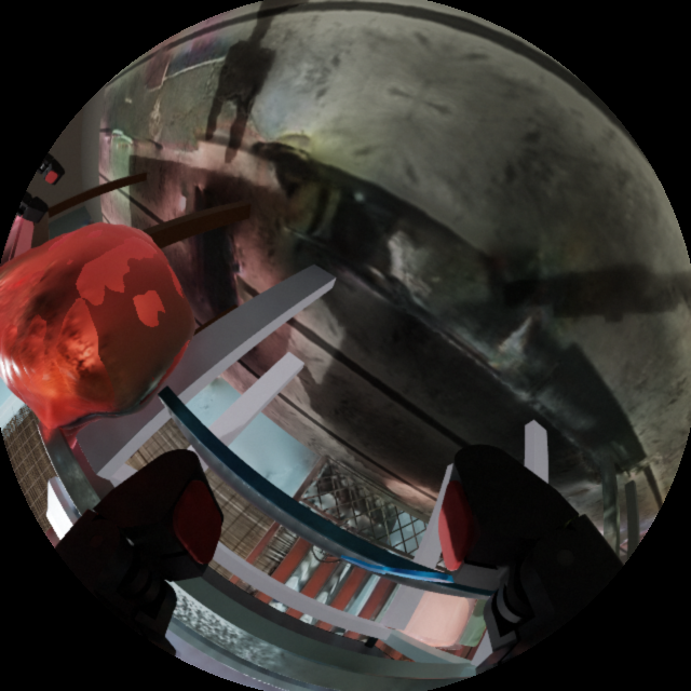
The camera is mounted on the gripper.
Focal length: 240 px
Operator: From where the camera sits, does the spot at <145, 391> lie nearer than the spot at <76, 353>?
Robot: no
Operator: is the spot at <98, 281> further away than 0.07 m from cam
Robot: yes
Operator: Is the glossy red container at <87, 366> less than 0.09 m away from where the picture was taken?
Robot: no
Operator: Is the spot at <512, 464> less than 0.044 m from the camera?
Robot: no
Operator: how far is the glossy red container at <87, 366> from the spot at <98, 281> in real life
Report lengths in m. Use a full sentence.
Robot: The distance separating the spot at <98, 281> and the glossy red container at <87, 366> is roughly 0.092 m.
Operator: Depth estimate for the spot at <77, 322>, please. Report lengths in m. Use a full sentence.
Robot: The spot at <77, 322> appears at a camera distance of 0.134 m.
